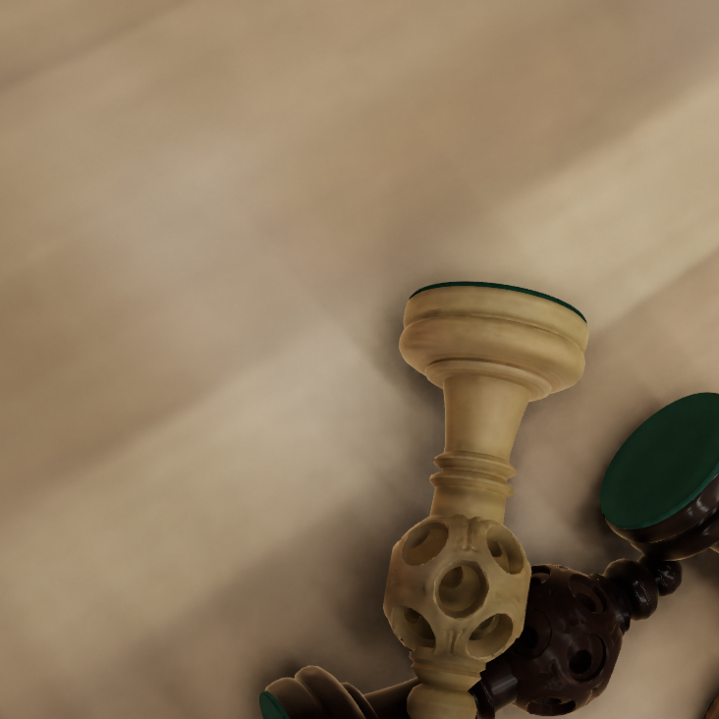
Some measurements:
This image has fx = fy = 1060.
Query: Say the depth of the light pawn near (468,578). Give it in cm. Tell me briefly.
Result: Roughly 14.5 cm.
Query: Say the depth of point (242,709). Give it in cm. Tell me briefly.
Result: Roughly 16.4 cm.
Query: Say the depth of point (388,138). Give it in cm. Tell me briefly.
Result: Roughly 17.4 cm.
